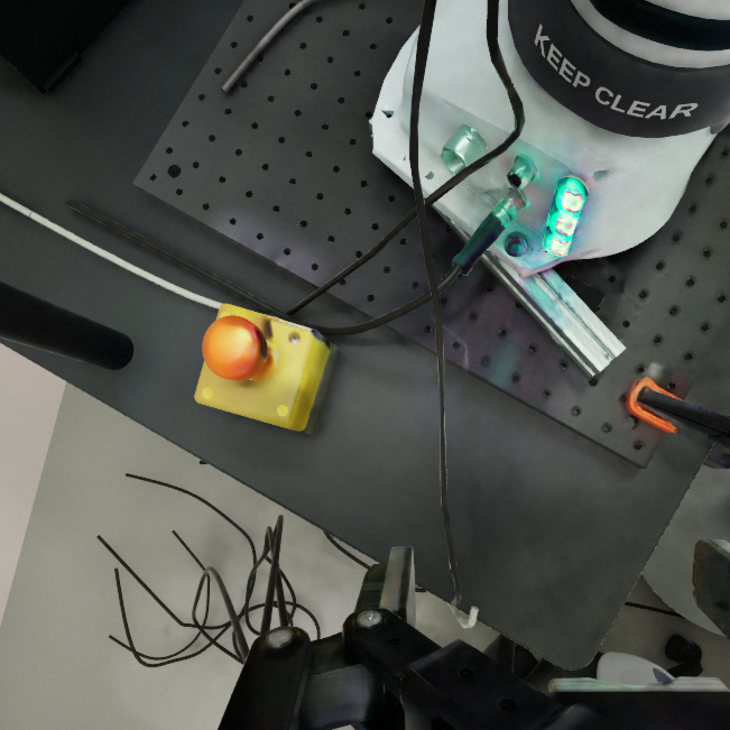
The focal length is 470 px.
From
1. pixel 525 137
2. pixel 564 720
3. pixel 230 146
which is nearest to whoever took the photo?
pixel 564 720

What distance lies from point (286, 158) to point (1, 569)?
131.0 centimetres

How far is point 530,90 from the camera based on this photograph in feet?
0.831

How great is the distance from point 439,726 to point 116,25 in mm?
574

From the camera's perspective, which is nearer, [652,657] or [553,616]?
[553,616]

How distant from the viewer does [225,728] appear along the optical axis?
71 mm

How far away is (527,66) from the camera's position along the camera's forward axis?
24.6 centimetres

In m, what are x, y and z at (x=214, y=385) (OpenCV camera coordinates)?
(-0.101, 0.018, 0.337)

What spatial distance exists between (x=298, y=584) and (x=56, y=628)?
23.55 inches

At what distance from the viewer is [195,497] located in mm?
1142

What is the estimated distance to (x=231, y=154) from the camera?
41.9 cm

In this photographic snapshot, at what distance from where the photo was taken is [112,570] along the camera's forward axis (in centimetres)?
114.1

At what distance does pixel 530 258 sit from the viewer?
0.328 meters

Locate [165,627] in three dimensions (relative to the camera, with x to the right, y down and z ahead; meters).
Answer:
(-0.469, 0.632, 1.090)

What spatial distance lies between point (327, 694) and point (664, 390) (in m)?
0.327

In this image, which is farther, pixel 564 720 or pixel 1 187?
pixel 1 187

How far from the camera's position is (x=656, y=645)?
35.91 inches
